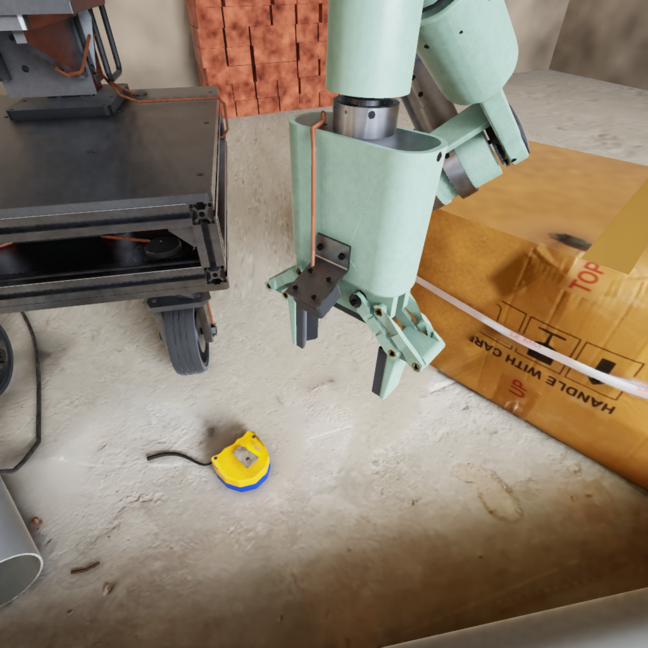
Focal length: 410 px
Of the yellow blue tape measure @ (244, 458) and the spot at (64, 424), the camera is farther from the spot at (64, 424).
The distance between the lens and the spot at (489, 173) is 42 cm.
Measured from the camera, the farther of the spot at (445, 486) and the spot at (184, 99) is the spot at (184, 99).
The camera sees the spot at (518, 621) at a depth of 39 cm.
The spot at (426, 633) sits 46 cm from the camera.
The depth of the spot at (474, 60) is 29 cm.
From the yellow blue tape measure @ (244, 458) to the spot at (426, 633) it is 30 cm.
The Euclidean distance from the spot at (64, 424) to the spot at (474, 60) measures 74 cm.
